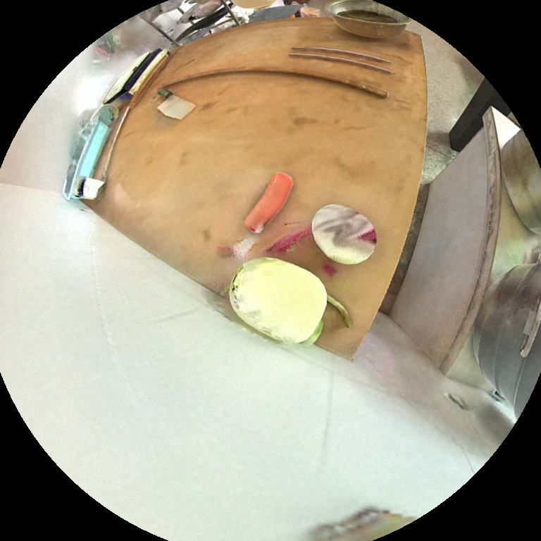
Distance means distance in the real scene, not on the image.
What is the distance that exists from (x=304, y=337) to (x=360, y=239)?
13.6 centimetres

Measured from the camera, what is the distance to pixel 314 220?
0.774 ft

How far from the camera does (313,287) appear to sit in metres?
0.223

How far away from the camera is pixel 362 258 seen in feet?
0.703

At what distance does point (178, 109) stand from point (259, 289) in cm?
54.7

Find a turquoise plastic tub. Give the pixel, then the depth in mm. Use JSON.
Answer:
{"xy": [93, 141], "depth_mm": 489}

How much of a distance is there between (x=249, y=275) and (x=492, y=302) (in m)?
0.469

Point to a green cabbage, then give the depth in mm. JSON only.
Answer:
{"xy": [287, 310], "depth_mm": 218}

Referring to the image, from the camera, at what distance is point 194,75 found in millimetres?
356

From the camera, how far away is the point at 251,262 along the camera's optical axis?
244 mm

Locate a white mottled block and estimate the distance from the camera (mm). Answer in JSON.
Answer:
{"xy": [87, 187], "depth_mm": 444}

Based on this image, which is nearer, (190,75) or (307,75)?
(307,75)

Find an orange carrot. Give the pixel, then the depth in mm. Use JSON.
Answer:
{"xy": [266, 204], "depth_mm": 274}

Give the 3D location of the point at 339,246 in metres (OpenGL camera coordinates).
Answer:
(0.084, 0.029, -0.230)

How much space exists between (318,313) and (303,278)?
44 millimetres

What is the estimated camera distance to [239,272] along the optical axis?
24.3 cm

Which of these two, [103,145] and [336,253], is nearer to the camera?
[336,253]

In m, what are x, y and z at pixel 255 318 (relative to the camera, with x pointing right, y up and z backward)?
(-0.018, -0.058, -0.233)

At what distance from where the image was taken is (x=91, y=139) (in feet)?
1.570

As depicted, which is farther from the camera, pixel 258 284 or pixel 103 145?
pixel 103 145

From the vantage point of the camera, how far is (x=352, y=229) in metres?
0.228
